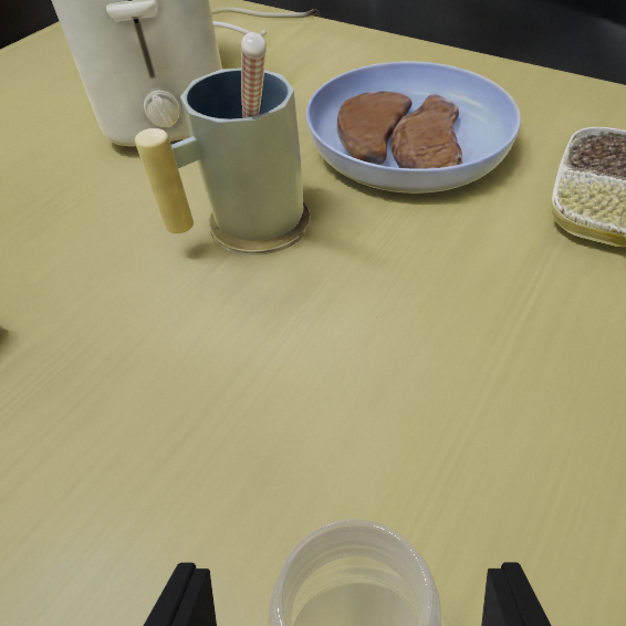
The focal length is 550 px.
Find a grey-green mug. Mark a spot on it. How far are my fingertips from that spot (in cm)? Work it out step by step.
Where the fingertips would meet: pixel (349, 606), depth ≈ 12.4 cm
Grey-green mug: pixel (240, 154), depth ≈ 40.4 cm
Forward = object depth - fingertip depth = 40.4 - 12.4 = 28.0 cm
Right of the fingertips ≈ -8.5 cm
Down from the fingertips ≈ -22.4 cm
Straight-line distance = √(forward² + right² + down²) = √(28.0² + (-8.5)² + (-22.4)²) = 36.9 cm
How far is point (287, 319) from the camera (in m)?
0.424
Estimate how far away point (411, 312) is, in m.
0.428
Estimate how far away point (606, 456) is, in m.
0.352
